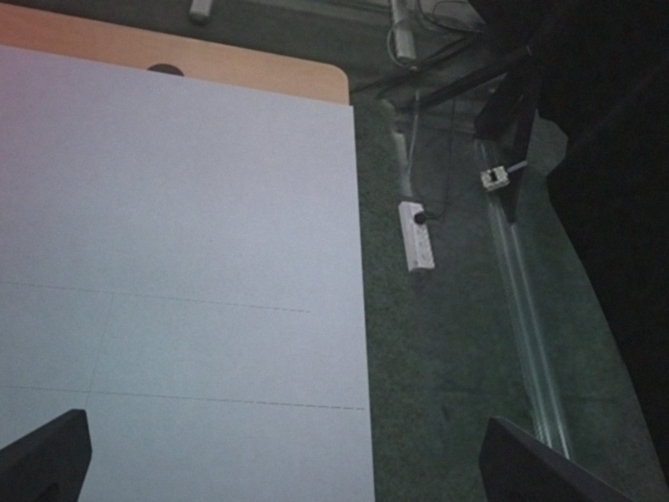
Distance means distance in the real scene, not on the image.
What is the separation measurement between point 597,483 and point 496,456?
26mm

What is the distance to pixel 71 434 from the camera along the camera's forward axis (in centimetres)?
9.4

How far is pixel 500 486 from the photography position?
3.95 inches

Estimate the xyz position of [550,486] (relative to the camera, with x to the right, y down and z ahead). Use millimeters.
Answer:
(37, 40, 83)

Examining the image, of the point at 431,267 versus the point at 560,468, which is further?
the point at 431,267

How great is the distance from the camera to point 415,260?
139.5 centimetres

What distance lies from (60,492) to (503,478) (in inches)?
3.51

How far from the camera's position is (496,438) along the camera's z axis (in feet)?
0.339

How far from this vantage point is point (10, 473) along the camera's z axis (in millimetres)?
74

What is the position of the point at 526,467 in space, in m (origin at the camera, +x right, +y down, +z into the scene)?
(0.036, 0.040, 0.090)

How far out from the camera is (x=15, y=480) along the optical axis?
0.075 m

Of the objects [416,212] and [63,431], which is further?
[416,212]

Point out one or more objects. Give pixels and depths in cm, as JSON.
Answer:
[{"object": "white power strip", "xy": [421, 248], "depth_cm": 142.3}]

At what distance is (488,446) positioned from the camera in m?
0.107

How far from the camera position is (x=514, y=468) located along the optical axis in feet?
0.310

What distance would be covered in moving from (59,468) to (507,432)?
0.089m

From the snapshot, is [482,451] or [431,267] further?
[431,267]
